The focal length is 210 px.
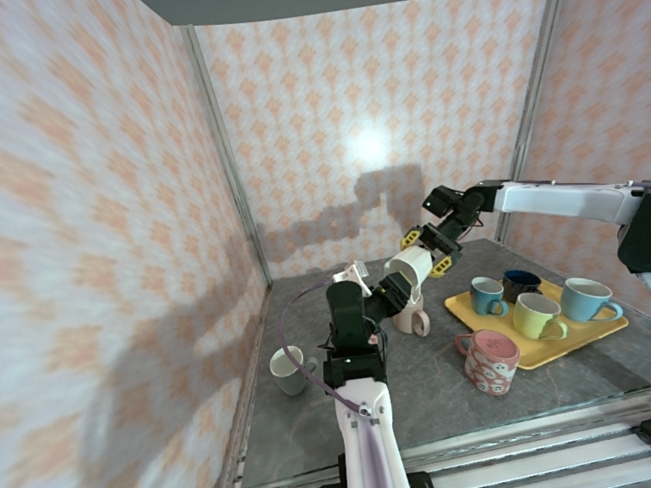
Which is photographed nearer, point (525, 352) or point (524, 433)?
point (524, 433)

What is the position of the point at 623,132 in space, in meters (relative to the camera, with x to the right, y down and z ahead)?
(0.880, -0.330, 0.616)

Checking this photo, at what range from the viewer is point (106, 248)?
310 millimetres

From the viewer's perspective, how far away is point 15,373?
20.5 cm

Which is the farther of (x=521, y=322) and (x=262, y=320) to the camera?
(x=262, y=320)

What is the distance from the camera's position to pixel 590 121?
67.8cm

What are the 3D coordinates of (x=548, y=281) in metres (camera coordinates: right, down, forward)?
(0.801, 0.133, 0.753)

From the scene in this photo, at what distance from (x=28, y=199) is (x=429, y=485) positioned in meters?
0.697

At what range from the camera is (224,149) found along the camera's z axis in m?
0.785

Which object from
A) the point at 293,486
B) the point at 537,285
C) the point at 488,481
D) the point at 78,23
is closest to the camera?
the point at 78,23

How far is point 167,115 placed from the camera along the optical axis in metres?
0.516

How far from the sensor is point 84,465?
0.788ft

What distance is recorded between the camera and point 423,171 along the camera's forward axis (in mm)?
906

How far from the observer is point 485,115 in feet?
2.742

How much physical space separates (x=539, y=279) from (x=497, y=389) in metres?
0.396

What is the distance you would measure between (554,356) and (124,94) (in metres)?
1.096

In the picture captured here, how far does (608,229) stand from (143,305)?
1.286 m

